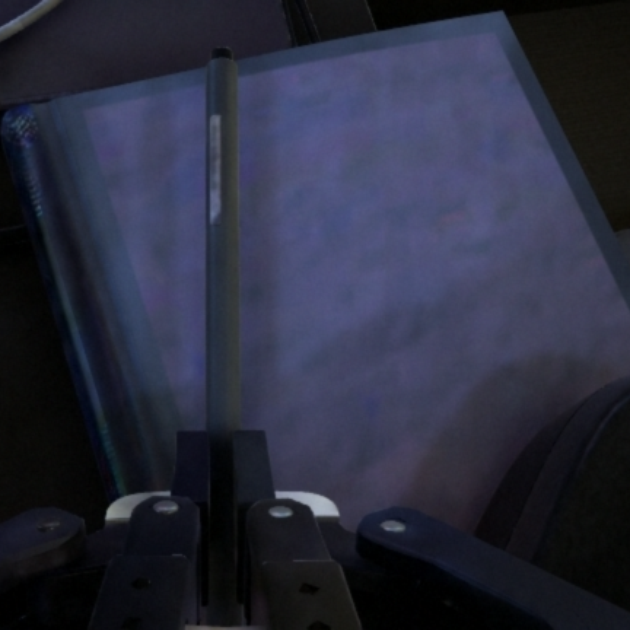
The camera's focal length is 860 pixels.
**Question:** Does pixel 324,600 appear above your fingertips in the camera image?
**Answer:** no

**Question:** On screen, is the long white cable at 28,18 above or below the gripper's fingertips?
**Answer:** above

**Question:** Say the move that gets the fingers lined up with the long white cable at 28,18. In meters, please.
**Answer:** left: 0.07 and up: 0.11

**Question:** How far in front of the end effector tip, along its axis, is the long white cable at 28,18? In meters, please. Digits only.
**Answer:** 0.13

